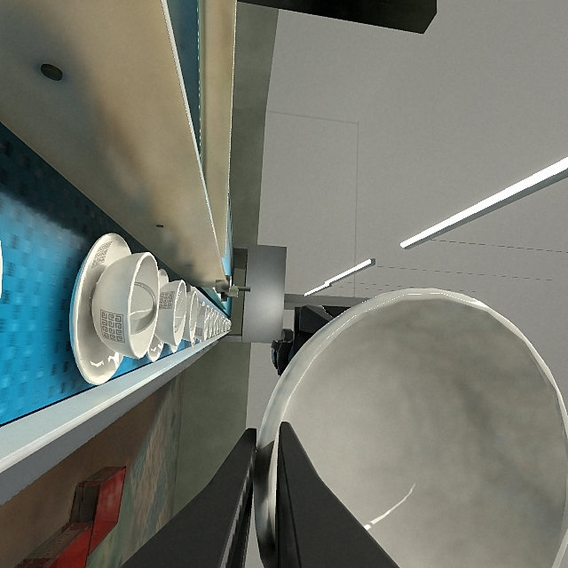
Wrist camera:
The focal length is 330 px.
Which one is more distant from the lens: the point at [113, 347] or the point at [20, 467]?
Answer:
the point at [113, 347]
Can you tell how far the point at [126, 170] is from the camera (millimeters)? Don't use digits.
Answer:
two hundred sixty-nine millimetres
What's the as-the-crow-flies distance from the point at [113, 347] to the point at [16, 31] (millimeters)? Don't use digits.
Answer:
two hundred fifty-four millimetres
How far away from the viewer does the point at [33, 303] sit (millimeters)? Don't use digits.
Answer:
two hundred fifty-two millimetres
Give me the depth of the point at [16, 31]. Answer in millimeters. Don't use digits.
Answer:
one hundred forty-two millimetres
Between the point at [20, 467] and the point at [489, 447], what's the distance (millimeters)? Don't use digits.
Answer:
two hundred ninety-four millimetres
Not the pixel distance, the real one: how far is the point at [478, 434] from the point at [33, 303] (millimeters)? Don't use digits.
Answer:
two hundred ninety-nine millimetres
